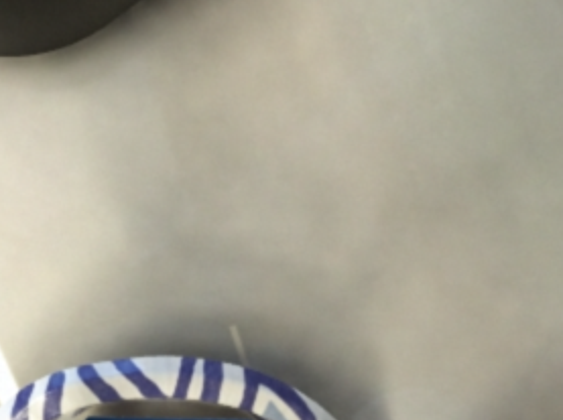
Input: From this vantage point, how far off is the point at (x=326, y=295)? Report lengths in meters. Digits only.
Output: 0.148
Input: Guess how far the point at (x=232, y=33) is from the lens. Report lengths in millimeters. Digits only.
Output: 135
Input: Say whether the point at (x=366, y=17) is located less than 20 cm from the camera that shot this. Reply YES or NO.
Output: YES
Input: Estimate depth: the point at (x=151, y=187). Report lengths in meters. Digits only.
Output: 0.127
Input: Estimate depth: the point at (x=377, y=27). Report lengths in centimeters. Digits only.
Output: 15.0
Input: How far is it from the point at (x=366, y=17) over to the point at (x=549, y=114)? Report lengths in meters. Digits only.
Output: 0.071
